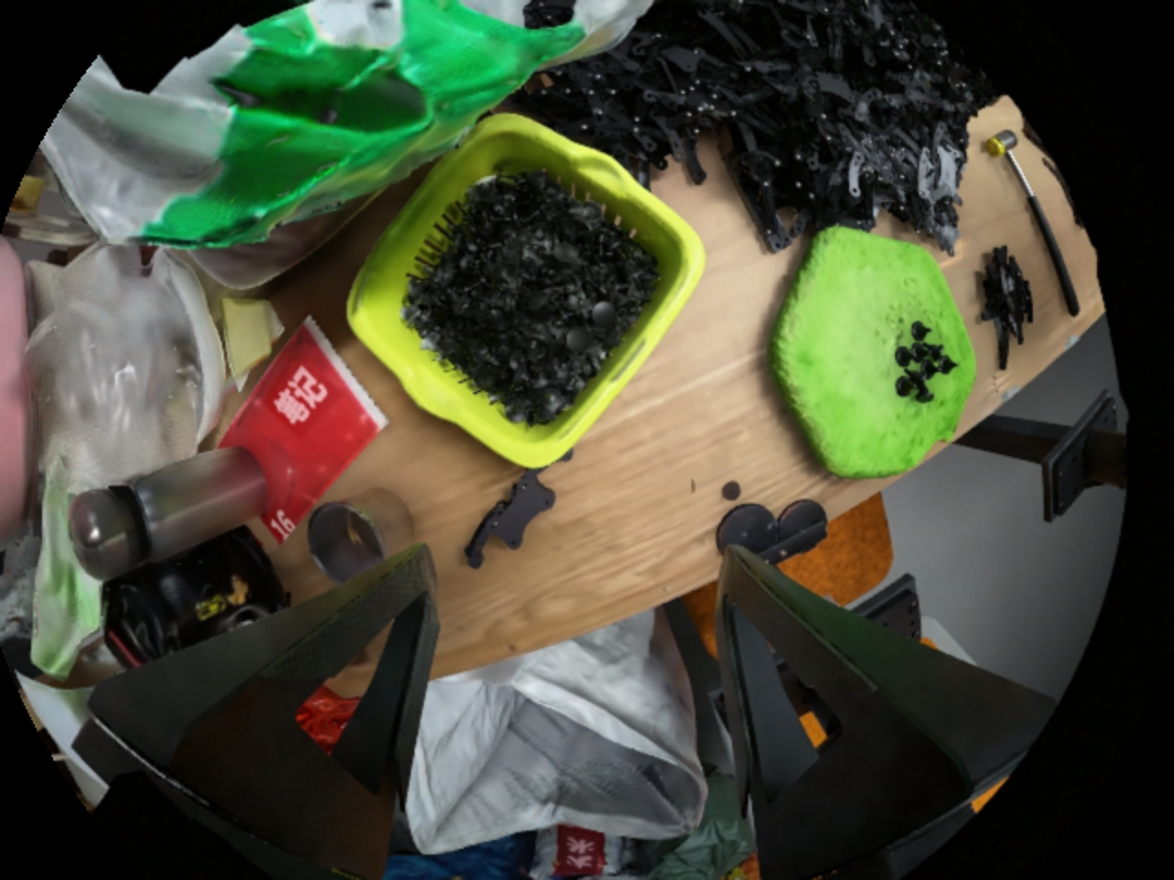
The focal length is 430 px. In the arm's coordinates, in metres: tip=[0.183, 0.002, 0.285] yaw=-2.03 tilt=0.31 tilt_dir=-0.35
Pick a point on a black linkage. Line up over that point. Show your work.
Black linkage: at (525, 505)
Going straight down, the gripper lands at: (592, 444)
Gap right in the image ≈ -0.045 m
Gap up in the image ≈ -0.039 m
Image right, in the arm's axes = (cos(yaw), sin(yaw)) = (cos(-2.03), sin(-2.03)) = (-0.443, -0.896)
Image up, in the arm's axes = (-sin(yaw), cos(yaw)) = (0.896, -0.443)
Move = gap right × image right + gap up × image up = -0.045 × (-0.443, -0.896) + (-0.039) × (0.896, -0.443) = (-0.015, 0.058) m
New position = tip + move = (0.183, 0.002) + (-0.015, 0.058) = (0.168, 0.060) m
Length of the move = √((-0.015)² + 0.058²) = 0.060 m
Lined up before moving (within 0.02 m)? 0.060 ≥ 0.02, so no
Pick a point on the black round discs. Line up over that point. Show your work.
Black round discs: at (765, 536)
Going straight down, the gripper lands at: (592, 444)
Gap right in the image ≈ 0.132 m
Gap up in the image ≈ -0.069 m
Image right, in the arm's axes = (cos(yaw), sin(yaw)) = (cos(-2.03), sin(-2.03)) = (-0.443, -0.896)
Image up, in the arm's axes = (-sin(yaw), cos(yaw)) = (0.896, -0.443)
Move = gap right × image right + gap up × image up = 0.132 × (-0.443, -0.896) + (-0.069) × (0.896, -0.443) = (-0.120, -0.088) m
New position = tip + move = (0.183, 0.002) + (-0.120, -0.088) = (0.063, -0.086) m
Length of the move = √((-0.120)² + (-0.088)²) = 0.149 m
Lined up before moving (within 0.02 m)? 0.149 ≥ 0.02, so no
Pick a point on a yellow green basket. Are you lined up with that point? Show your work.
Yellow green basket: at (507, 145)
Going straight down, the gripper lands at: (592, 444)
Gap right in the image ≈ -0.056 m
Gap up in the image ≈ 0.203 m
Image right, in the arm's axes = (cos(yaw), sin(yaw)) = (cos(-2.03), sin(-2.03)) = (-0.443, -0.896)
Image up, in the arm's axes = (-sin(yaw), cos(yaw)) = (0.896, -0.443)
Move = gap right × image right + gap up × image up = -0.056 × (-0.443, -0.896) + 0.203 × (0.896, -0.443) = (0.207, -0.040) m
New position = tip + move = (0.183, 0.002) + (0.207, -0.040) = (0.390, -0.038) m
Length of the move = √(0.207² + (-0.040)²) = 0.211 m
Lined up (within 0.02 m)? 0.211 ≥ 0.02, so no
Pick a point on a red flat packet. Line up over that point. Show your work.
Red flat packet: at (292, 396)
Going straight down, the gripper lands at: (592, 444)
Gap right in the image ≈ -0.251 m
Gap up in the image ≈ 0.038 m
Image right, in the arm's axes = (cos(yaw), sin(yaw)) = (cos(-2.03), sin(-2.03)) = (-0.443, -0.896)
Image up, in the arm's axes = (-sin(yaw), cos(yaw)) = (0.896, -0.443)
Move = gap right × image right + gap up × image up = -0.251 × (-0.443, -0.896) + 0.038 × (0.896, -0.443) = (0.145, 0.208) m
New position = tip + move = (0.183, 0.002) + (0.145, 0.208) = (0.328, 0.210) m
Length of the move = √(0.145² + 0.208²) = 0.254 m
Lined up before moving (within 0.02 m)? 0.254 ≥ 0.02, so no
